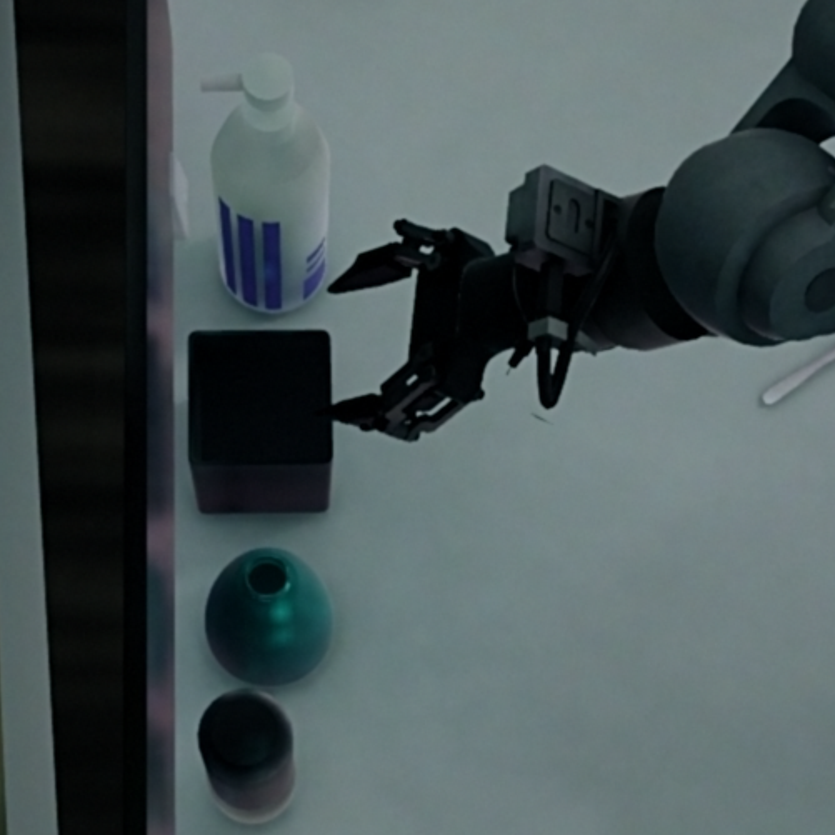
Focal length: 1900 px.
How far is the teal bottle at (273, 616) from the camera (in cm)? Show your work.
Physical size ≈ 7.9 cm
Edge pixels: (205, 616), (332, 616)
Apparent size = 332 − 205 = 127 px
Distance = focal length × physical size / apparent size = 1900 × 7.9 / 127 = 118.2 cm
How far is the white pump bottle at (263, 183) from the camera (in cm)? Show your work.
Physical size ≈ 6.9 cm
Edge pixels: (213, 189), (329, 176)
Apparent size = √((329 − 213)² + (189 − 176)²) = 117 px
Distance = focal length × physical size / apparent size = 1900 × 6.9 / 117 = 112.1 cm
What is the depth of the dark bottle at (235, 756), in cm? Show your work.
Physical size ≈ 4.8 cm
Edge pixels: (203, 760), (293, 751)
Apparent size = √((293 − 203)² + (760 − 751)²) = 90 px
Distance = focal length × physical size / apparent size = 1900 × 4.8 / 90 = 101.3 cm
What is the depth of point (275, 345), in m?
1.175
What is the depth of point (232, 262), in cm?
121.2
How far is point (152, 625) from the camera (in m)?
1.008
